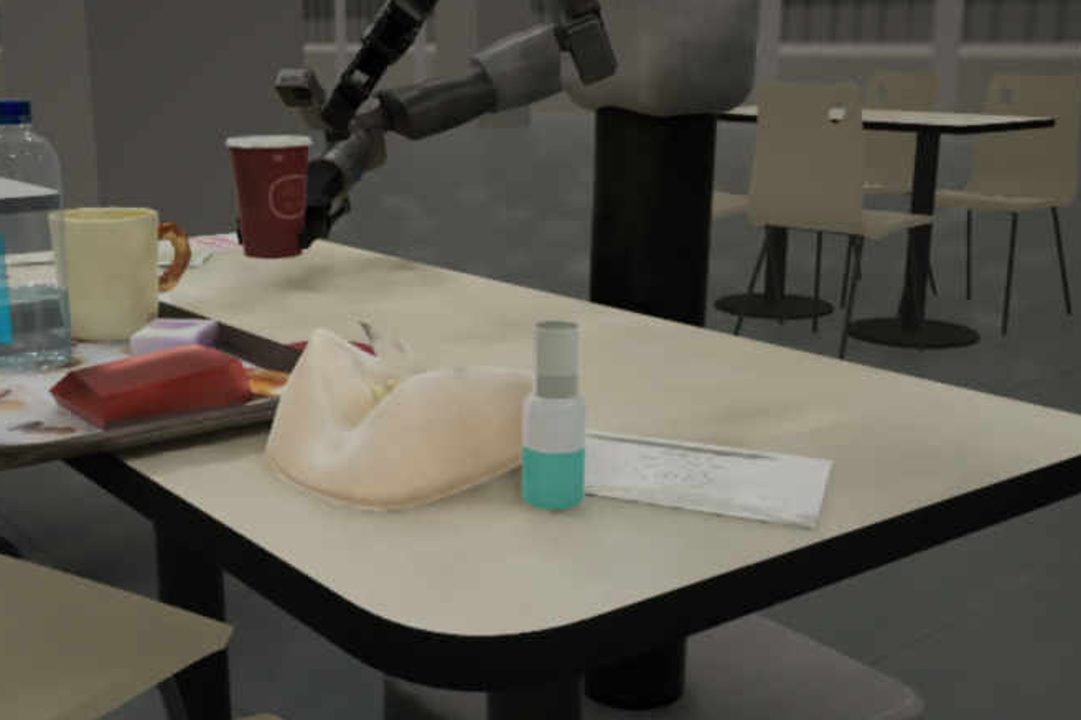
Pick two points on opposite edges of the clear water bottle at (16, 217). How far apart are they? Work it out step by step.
Physical size ≈ 18.6 cm
Edge pixels: (11, 125), (27, 371)
Apparent size = √((27 - 11)² + (371 - 125)²) = 247 px
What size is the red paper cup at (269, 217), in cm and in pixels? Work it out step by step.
Physical size ≈ 11.6 cm
Edge pixels: (268, 148), (271, 258)
Apparent size = √((271 - 268)² + (258 - 148)²) = 110 px
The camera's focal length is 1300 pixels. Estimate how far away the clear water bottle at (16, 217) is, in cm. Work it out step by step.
Depth = focal length · physical size / apparent size = 1300 · 18.6 / 247 = 97.9 cm
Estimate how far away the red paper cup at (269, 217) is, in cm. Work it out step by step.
Depth = focal length · physical size / apparent size = 1300 · 11.6 / 110 = 137.1 cm
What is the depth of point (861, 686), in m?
1.57
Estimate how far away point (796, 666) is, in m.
1.61
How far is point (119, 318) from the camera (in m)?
1.10
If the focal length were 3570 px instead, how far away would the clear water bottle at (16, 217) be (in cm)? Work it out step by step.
Depth = focal length · physical size / apparent size = 3570 · 18.6 / 247 = 268.8 cm
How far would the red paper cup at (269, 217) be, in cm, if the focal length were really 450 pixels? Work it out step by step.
Depth = focal length · physical size / apparent size = 450 · 11.6 / 110 = 47.5 cm
